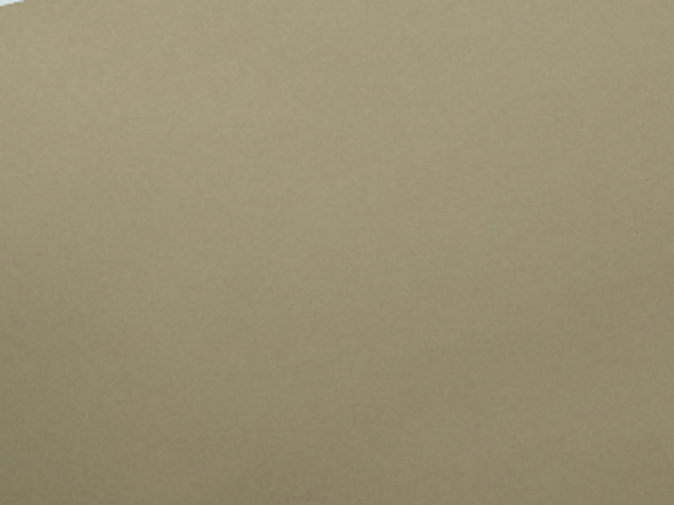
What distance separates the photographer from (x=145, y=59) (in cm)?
379.8

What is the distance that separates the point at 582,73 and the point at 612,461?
61.2 centimetres

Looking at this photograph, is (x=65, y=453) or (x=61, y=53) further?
(x=65, y=453)

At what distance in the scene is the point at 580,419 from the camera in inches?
171.30

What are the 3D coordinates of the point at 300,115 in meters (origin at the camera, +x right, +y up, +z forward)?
(-0.033, 0.124, 3.901)

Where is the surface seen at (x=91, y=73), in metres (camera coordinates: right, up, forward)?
(-0.217, 0.158, 3.797)

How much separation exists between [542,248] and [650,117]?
0.192 metres

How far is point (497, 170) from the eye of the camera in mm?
4022

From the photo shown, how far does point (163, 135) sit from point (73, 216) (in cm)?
12.6

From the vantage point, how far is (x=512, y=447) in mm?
4362

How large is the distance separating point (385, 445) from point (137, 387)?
0.297 meters

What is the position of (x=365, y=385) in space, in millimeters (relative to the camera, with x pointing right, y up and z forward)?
(28, -131, 4229)

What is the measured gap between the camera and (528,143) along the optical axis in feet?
13.132

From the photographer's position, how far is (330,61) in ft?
12.646

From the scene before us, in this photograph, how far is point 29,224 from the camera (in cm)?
393.3

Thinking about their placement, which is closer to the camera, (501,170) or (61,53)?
(61,53)

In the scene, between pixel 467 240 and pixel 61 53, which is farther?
pixel 467 240

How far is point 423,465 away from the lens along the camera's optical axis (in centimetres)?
435.2

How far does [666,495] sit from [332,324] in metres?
0.523

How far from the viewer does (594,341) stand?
4256 millimetres

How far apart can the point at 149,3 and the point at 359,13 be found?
0.196 metres
